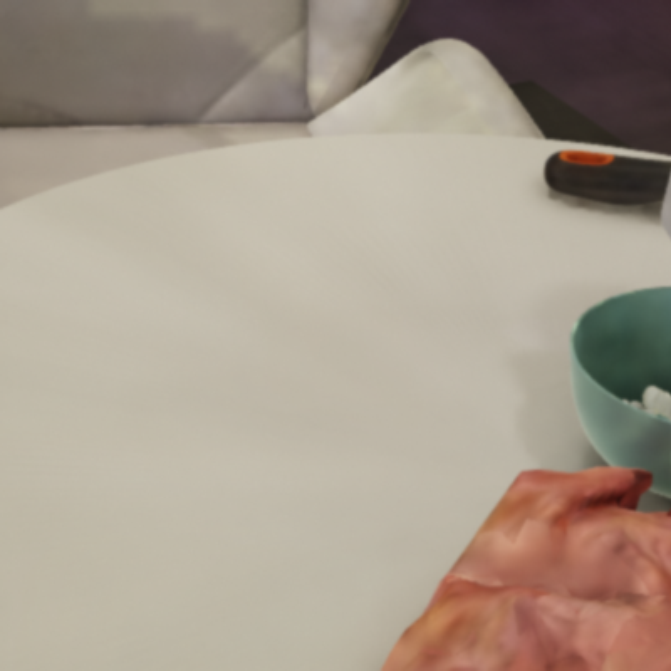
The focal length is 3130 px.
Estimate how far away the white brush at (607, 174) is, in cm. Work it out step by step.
Physical size ≈ 3.3 cm
Endpoints: (604, 202), (610, 154)
Apparent size = sqrt((610 - 604)^2 + (202 - 154)^2) = 48 px
Distance from the camera = focal length * physical size / apparent size = 3130 * 3.3 / 48 = 215.2 cm
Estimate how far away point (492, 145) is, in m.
2.165
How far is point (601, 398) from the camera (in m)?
1.748
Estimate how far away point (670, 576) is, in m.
1.584
